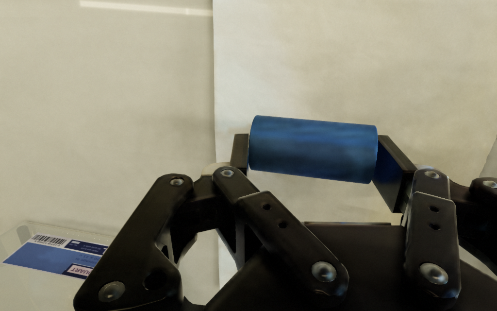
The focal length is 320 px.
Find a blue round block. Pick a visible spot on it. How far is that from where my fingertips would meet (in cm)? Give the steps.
Where the fingertips would meet: at (306, 147), depth ≈ 17.1 cm
Blue round block: at (326, 142), depth ≈ 14.7 cm
Ahead = object depth − fingertip depth = 14.7 − 17.1 = -2.4 cm
Right of the fingertips ≈ 0.5 cm
Down from the fingertips ≈ -0.1 cm
Distance = √(ahead² + right² + down²) = √((-2.4)² + 0.5² + (-0.1)²) = 2.5 cm
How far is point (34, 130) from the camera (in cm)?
25.9
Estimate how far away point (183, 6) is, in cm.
19.3
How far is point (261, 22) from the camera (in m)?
0.187
